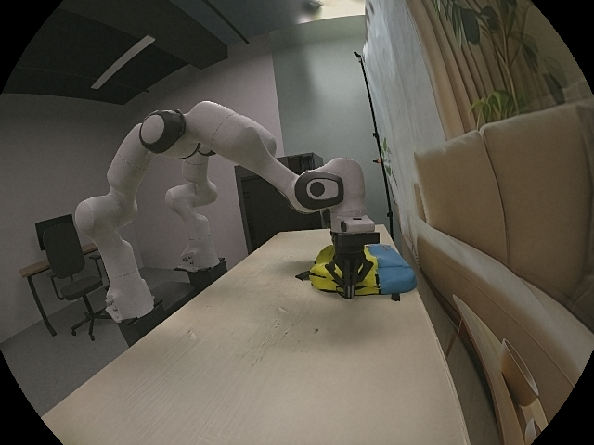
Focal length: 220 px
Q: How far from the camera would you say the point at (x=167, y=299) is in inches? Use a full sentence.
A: From the viewpoint of this photo, the point at (x=167, y=299) is 32.8 inches away.
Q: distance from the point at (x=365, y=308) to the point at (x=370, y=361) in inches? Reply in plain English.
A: Straight-line distance, the point at (x=365, y=308) to the point at (x=370, y=361): 7.3 inches.
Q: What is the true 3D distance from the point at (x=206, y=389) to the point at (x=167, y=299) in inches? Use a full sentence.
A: The straight-line distance between the point at (x=206, y=389) and the point at (x=167, y=299) is 26.8 inches.
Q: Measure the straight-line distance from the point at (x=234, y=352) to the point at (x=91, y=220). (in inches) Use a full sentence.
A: The Euclidean distance from the point at (x=234, y=352) to the point at (x=91, y=220) measures 19.4 inches.
